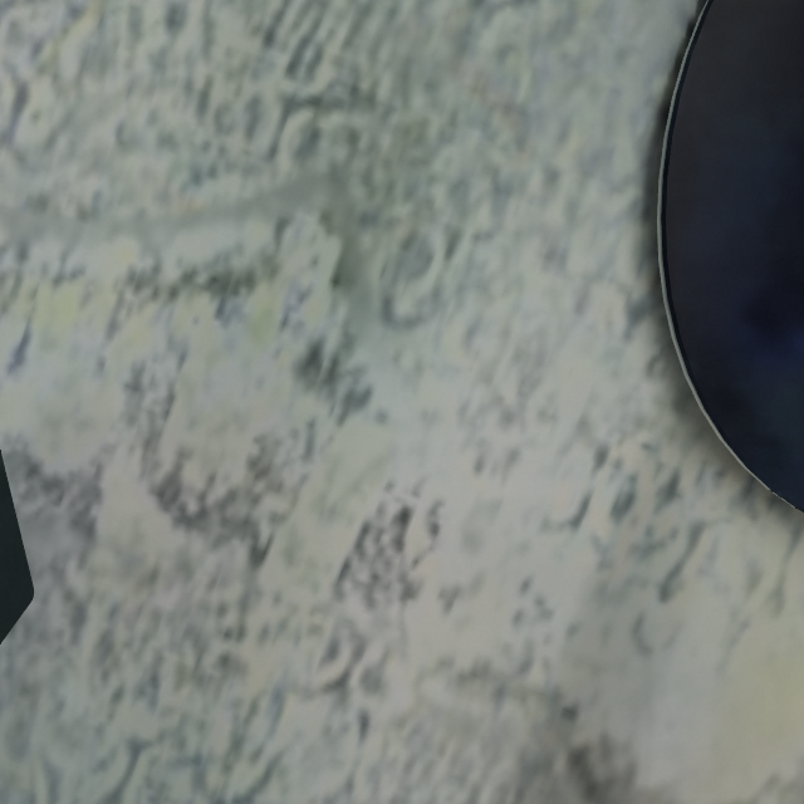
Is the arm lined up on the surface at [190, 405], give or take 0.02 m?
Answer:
no
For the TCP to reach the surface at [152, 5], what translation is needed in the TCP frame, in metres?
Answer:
left 0.04 m, up 0.04 m, forward 0.07 m
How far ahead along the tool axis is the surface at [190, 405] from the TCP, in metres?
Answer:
roughly 0.05 m
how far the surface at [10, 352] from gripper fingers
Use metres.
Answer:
roughly 0.08 m
